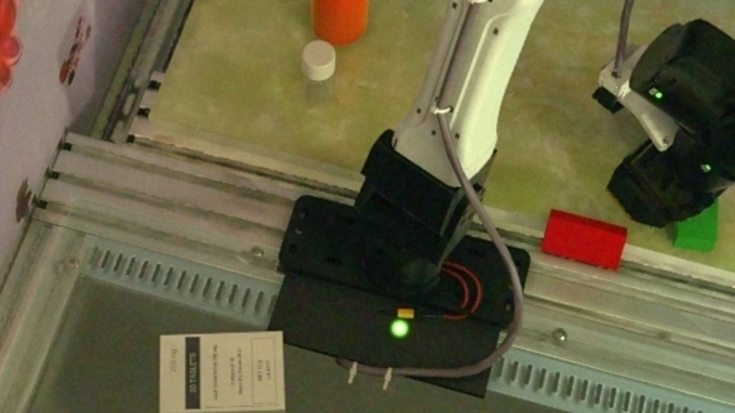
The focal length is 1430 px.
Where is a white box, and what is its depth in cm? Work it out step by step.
Pixel: (215, 386)
Opposite edges: (160, 378), (283, 373)
Span in pixels = √((283 - 160)² + (378 - 373)²) = 123 px
Real span ≈ 9.7 cm
Distance = focal length × real span / span in pixels = 1430 × 9.7 / 123 = 112.8 cm
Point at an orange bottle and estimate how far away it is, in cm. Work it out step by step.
Pixel: (340, 9)
Opposite edges: (311, 8), (367, 11)
Span in pixels = √((367 - 311)² + (11 - 8)²) = 56 px
Real span ≈ 5.0 cm
Distance = focal length × real span / span in pixels = 1430 × 5.0 / 56 = 127.7 cm
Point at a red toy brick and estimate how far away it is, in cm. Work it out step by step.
Pixel: (596, 240)
Opposite edges: (545, 229), (623, 249)
Span in pixels = √((623 - 545)² + (249 - 229)²) = 81 px
Real span ≈ 6.5 cm
Distance = focal length × real span / span in pixels = 1430 × 6.5 / 81 = 114.8 cm
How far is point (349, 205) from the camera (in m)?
1.20
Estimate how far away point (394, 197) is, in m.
1.08
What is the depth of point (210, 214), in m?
1.23
